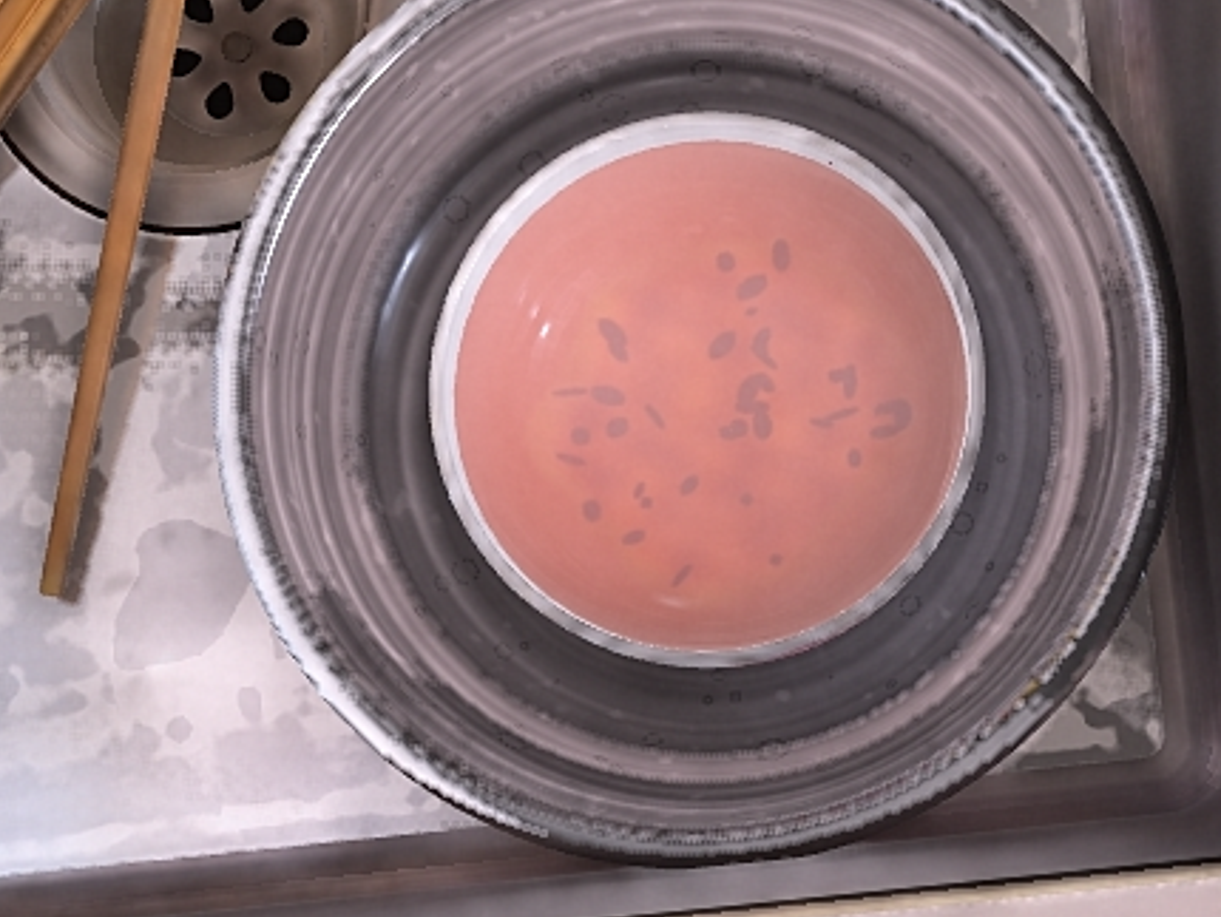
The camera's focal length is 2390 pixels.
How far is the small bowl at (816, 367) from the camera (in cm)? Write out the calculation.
Real size ≈ 11.8 cm
Edges: (707, 110), (707, 666)
Size in pixels = 666 − 110 = 556 px
Depth = focal length × real size / size in pixels = 2390 × 11.8 / 556 = 50.7 cm
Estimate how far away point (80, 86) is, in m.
0.607
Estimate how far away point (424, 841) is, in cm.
56.2
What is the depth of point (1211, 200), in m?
0.488
